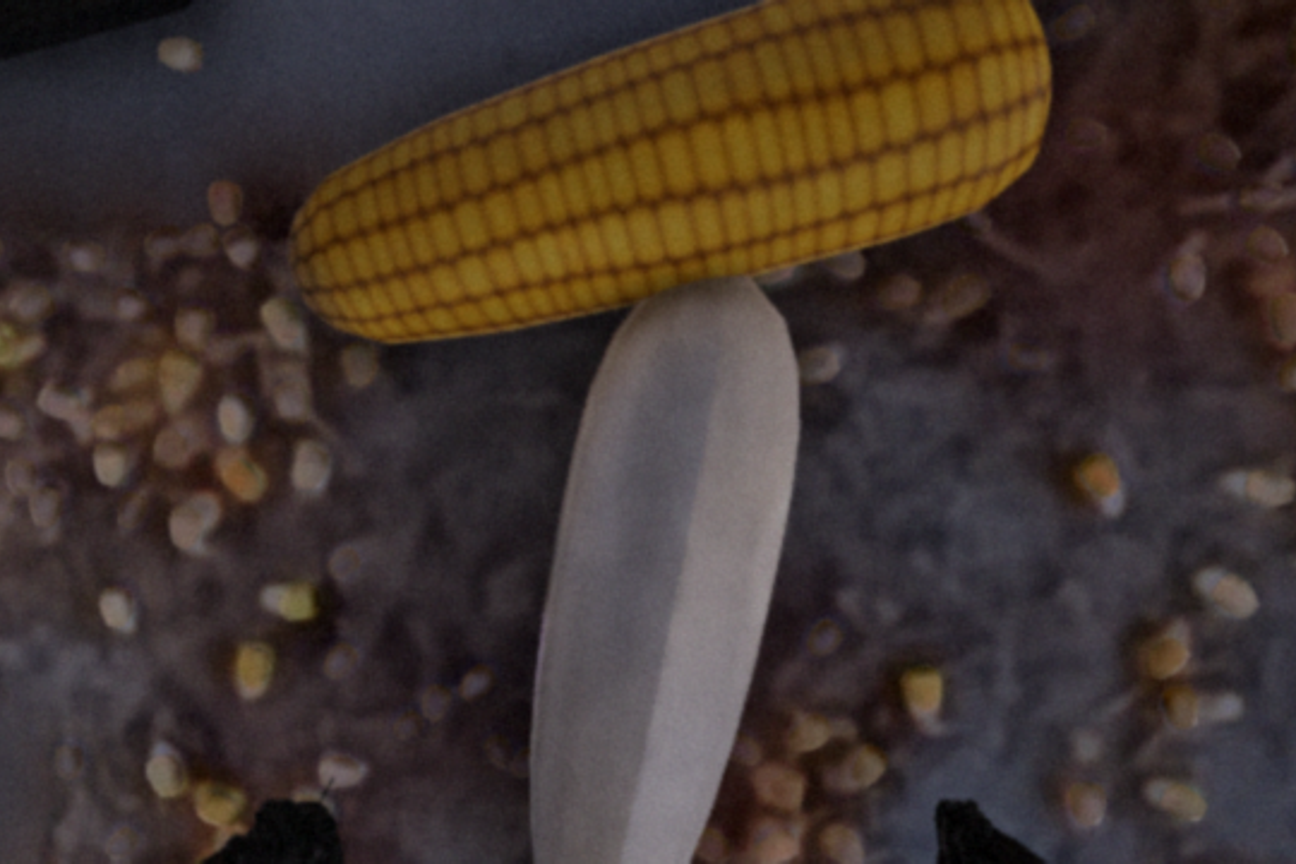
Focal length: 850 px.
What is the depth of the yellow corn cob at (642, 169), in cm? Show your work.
Real size ~ 13.5 cm
Endpoints: (288, 261), (1048, 64)
Size in pixels = sqrt((1048 - 288)**2 + (261 - 64)**2) = 785 px
Depth = focal length * real size / size in pixels = 850 * 13.5 / 785 = 14.6 cm
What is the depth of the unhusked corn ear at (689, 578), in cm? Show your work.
Real size ~ 4.2 cm
Endpoints: (554, 552), (770, 595)
Size in pixels = sqrt((770 - 554)**2 + (595 - 552)**2) = 220 px
Depth = focal length * real size / size in pixels = 850 * 4.2 / 220 = 16.2 cm
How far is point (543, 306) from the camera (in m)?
0.158
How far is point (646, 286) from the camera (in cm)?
15.7
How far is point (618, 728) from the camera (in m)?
0.154
